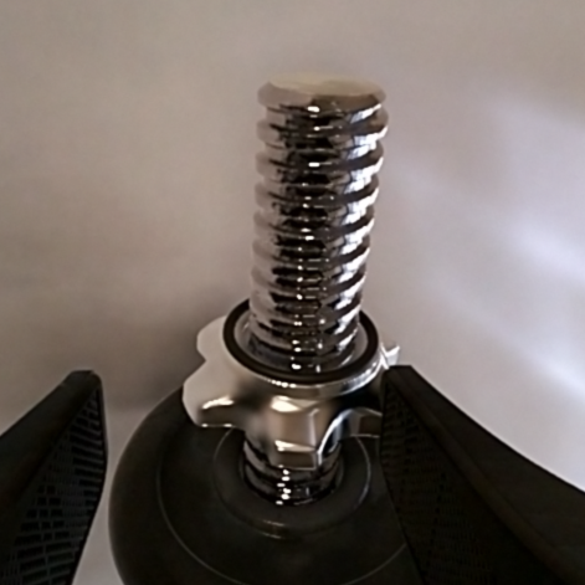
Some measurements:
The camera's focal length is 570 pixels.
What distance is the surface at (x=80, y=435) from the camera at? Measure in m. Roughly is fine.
0.10 meters
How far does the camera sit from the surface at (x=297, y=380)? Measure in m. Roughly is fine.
0.12 meters
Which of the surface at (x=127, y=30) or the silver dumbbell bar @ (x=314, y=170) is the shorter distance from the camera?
the silver dumbbell bar @ (x=314, y=170)
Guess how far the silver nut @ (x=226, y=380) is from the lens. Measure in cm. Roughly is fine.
12 centimeters
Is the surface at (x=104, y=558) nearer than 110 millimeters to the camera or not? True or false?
false
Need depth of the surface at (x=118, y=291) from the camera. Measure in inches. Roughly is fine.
6 inches
